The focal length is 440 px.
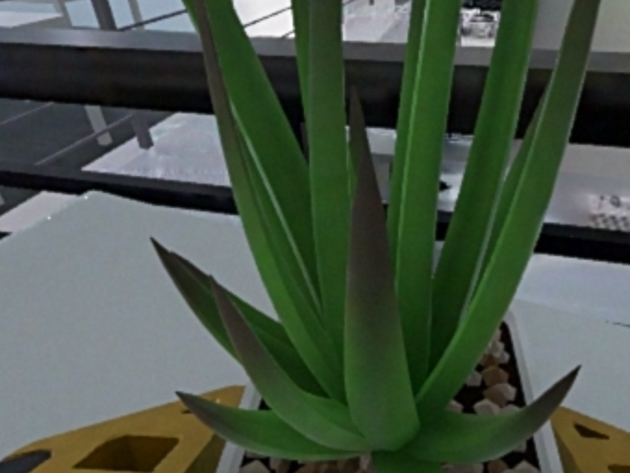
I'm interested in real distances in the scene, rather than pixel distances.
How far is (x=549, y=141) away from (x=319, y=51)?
0.02 m

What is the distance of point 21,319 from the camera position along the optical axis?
18.5 centimetres

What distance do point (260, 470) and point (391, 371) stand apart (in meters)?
0.04

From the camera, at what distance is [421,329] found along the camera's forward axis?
0.06m

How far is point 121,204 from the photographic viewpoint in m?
0.25

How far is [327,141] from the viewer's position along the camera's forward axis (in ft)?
0.12

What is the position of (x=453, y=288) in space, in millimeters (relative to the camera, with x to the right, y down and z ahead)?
(20, 7, 59)

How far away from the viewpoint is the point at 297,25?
5.9 centimetres

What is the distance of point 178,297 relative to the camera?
185mm

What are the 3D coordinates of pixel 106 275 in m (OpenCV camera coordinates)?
(-0.081, 0.014, 0.201)

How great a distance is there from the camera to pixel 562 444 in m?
0.07

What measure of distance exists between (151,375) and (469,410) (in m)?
0.11

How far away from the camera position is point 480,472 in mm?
66

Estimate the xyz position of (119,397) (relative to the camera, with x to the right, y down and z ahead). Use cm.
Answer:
(-5.6, 4.8, 15.1)

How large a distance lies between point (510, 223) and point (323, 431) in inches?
1.19

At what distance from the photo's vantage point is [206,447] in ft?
0.23
